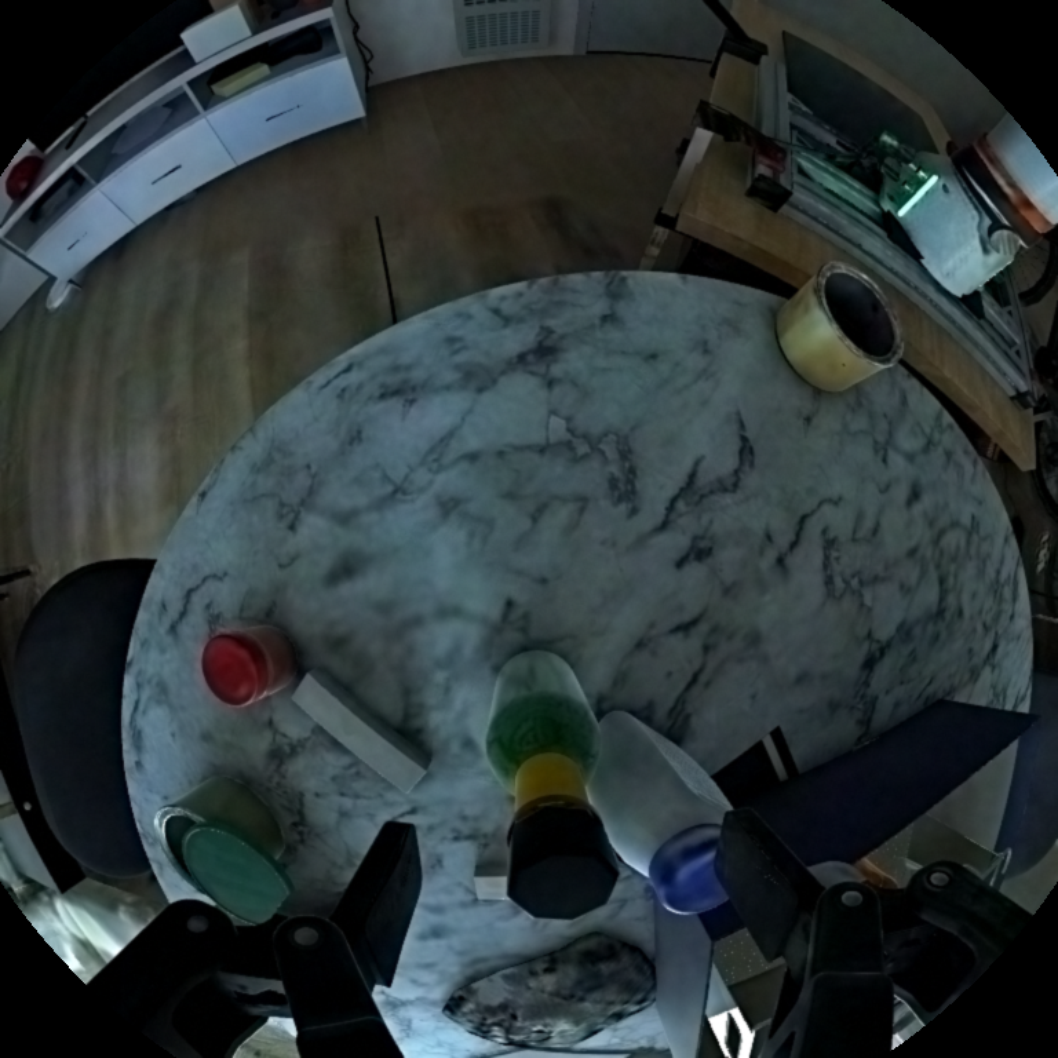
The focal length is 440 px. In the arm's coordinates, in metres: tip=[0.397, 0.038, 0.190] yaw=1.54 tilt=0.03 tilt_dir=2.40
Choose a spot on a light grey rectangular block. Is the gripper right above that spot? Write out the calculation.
Light grey rectangular block: at (362, 726)
Spot straight below the gripper: (540, 678)
Gap right in the picture ≈ -0.107 m
Gap up in the picture ≈ -0.029 m
Picture right, in the arm's axes = (cos(yaw), sin(yaw)) = (cos(1.54), sin(1.54)) = (0.031, 1.000)
Picture up, in the arm's axes = (-sin(yaw), cos(yaw)) = (-1.000, 0.031)
Move = gap right × picture right + gap up × picture up = -0.107 × (0.031, 1.000) + (-0.029) × (-1.000, 0.031) = (0.026, -0.108) m
New position = tip + move = (0.397, 0.038) + (0.026, -0.108) = (0.423, -0.070) m
Distance to move = √(0.026² + (-0.108)²) = 0.111 m
Lined up (within 0.02 m)? 0.111 ≥ 0.02, so no
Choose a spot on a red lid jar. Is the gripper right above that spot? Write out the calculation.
Red lid jar: at (276, 655)
Spot straight below the gripper: (540, 678)
Gap right in the picture ≈ -0.159 m
Gap up in the picture ≈ 0.014 m
Picture right, in the arm's axes = (cos(yaw), sin(yaw)) = (cos(1.54), sin(1.54)) = (0.031, 1.000)
Picture up, in the arm's axes = (-sin(yaw), cos(yaw)) = (-1.000, 0.031)
Move = gap right × picture right + gap up × picture up = -0.159 × (0.031, 1.000) + 0.014 × (-1.000, 0.031) = (-0.019, -0.159) m
New position = tip + move = (0.397, 0.038) + (-0.019, -0.159) = (0.378, -0.121) m
Distance to move = √((-0.019)² + (-0.159)²) = 0.160 m
Lined up (within 0.02 m)? 0.160 ≥ 0.02, so no
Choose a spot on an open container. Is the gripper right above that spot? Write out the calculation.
Open container: at (842, 351)
Spot straight below the gripper: (540, 678)
Gap right in the picture ≈ 0.201 m
Gap up in the picture ≈ 0.204 m
Picture right, in the arm's axes = (cos(yaw), sin(yaw)) = (cos(1.54), sin(1.54)) = (0.031, 1.000)
Picture up, in the arm's axes = (-sin(yaw), cos(yaw)) = (-1.000, 0.031)
Move = gap right × picture right + gap up × picture up = 0.201 × (0.031, 1.000) + 0.204 × (-1.000, 0.031) = (-0.198, 0.207) m
New position = tip + move = (0.397, 0.038) + (-0.198, 0.207) = (0.199, 0.245) m
Distance to move = √((-0.198)² + 0.207²) = 0.286 m
Lined up (within 0.02 m)? 0.286 ≥ 0.02, so no
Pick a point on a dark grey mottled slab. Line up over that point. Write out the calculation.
Dark grey mottled slab: at (532, 1006)
Spot straight below the gripper: (540, 678)
Gap right in the picture ≈ -0.006 m
Gap up in the picture ≈ -0.298 m
Picture right, in the arm's axes = (cos(yaw), sin(yaw)) = (cos(1.54), sin(1.54)) = (0.031, 1.000)
Picture up, in the arm's axes = (-sin(yaw), cos(yaw)) = (-1.000, 0.031)
Move = gap right × picture right + gap up × picture up = -0.006 × (0.031, 1.000) + (-0.298) × (-1.000, 0.031) = (0.298, -0.015) m
New position = tip + move = (0.397, 0.038) + (0.298, -0.015) = (0.695, 0.023) m
Distance to move = √(0.298² + (-0.015)²) = 0.298 m
Lined up before moving (within 0.02 m)? 0.298 ≥ 0.02, so no
